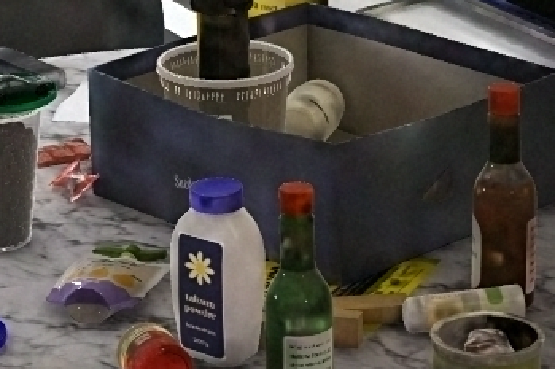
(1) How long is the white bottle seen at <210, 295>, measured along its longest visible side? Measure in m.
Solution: It's about 0.12 meters long.
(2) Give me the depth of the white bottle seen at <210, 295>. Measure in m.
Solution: 2.00 meters.
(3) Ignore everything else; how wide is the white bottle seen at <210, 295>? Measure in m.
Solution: It measures about 0.07 meters.
